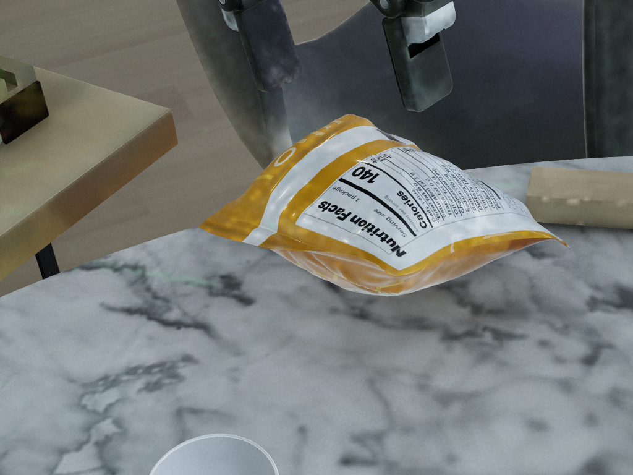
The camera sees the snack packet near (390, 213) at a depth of 454 mm.
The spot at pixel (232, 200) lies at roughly 1886 mm from the camera.
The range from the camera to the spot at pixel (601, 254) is 534 mm.
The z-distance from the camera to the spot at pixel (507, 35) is 1264 mm.
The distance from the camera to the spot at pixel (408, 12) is 416 mm.
